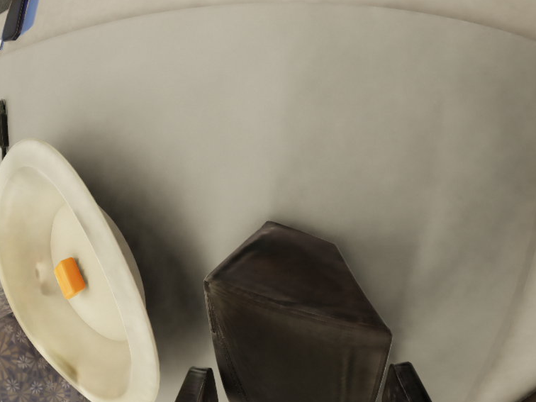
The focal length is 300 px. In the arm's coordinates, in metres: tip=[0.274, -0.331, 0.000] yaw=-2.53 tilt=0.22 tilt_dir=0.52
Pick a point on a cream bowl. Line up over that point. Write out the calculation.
Cream bowl: pixel (24, 202)
Going straight down, the gripper lands at: (313, 331)
Gap right in the image ≈ -0.171 m
Gap up in the image ≈ 0.049 m
Image right, in the arm's axes = (cos(yaw), sin(yaw)) = (cos(-2.53), sin(-2.53)) = (-0.819, -0.574)
Image up, in the arm's axes = (-sin(yaw), cos(yaw)) = (0.574, -0.819)
Move = gap right × image right + gap up × image up = -0.171 × (-0.819, -0.574) + 0.049 × (0.574, -0.819) = (0.168, 0.058) m
New position = tip + move = (0.274, -0.331) + (0.168, 0.058) = (0.442, -0.273) m
Length of the move = √(0.168² + 0.058²) = 0.178 m
Already lined up (within 0.02 m)? 0.178 ≥ 0.02, so no
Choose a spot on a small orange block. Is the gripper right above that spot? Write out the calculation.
Small orange block: pixel (69, 288)
Going straight down, the gripper lands at: (313, 331)
Gap right in the image ≈ -0.140 m
Gap up in the image ≈ -0.002 m
Image right, in the arm's axes = (cos(yaw), sin(yaw)) = (cos(-2.53), sin(-2.53)) = (-0.819, -0.574)
Image up, in the arm's axes = (-sin(yaw), cos(yaw)) = (0.574, -0.819)
Move = gap right × image right + gap up × image up = -0.140 × (-0.819, -0.574) + (-0.002) × (0.574, -0.819) = (0.114, 0.082) m
New position = tip + move = (0.274, -0.331) + (0.114, 0.082) = (0.388, -0.249) m
Length of the move = √(0.114² + 0.082²) = 0.140 m
Lined up (within 0.02 m)? 0.140 ≥ 0.02, so no
